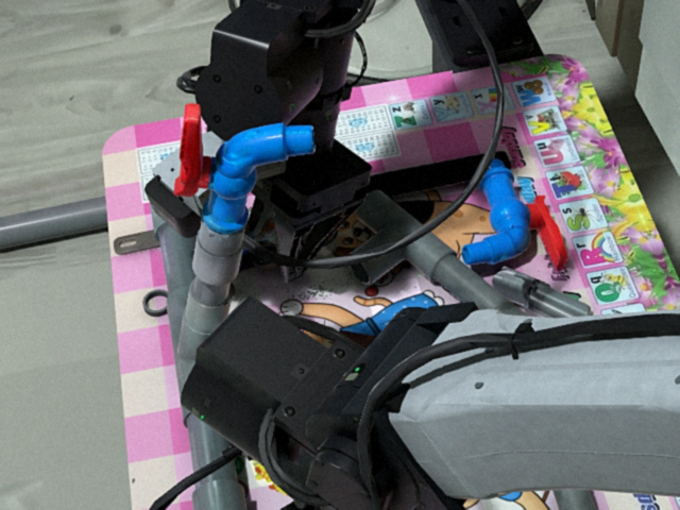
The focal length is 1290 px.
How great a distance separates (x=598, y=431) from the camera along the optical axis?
0.426 meters

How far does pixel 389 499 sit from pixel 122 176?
1.749 ft

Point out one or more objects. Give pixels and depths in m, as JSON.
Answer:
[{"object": "gray pipe assembly", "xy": [207, 271], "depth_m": 0.769}, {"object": "blue tap", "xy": [503, 215], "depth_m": 0.921}]

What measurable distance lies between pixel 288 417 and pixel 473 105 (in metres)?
0.514

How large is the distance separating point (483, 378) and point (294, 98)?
1.056 feet

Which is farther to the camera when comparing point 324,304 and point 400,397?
point 324,304

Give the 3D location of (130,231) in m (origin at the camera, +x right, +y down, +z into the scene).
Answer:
(-0.157, -0.018, 0.966)

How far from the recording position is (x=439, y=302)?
907mm

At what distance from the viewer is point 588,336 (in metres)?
0.444

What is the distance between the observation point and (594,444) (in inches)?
17.02

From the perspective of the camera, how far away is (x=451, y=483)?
49.9cm

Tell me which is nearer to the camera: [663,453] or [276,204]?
[663,453]

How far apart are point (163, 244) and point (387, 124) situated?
0.219 metres

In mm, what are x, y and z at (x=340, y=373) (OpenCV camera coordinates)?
(0, 54, 586)

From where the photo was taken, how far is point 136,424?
2.807 ft

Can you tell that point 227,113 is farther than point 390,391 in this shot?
Yes

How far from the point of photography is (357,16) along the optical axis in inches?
30.20

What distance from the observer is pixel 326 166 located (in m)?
0.856
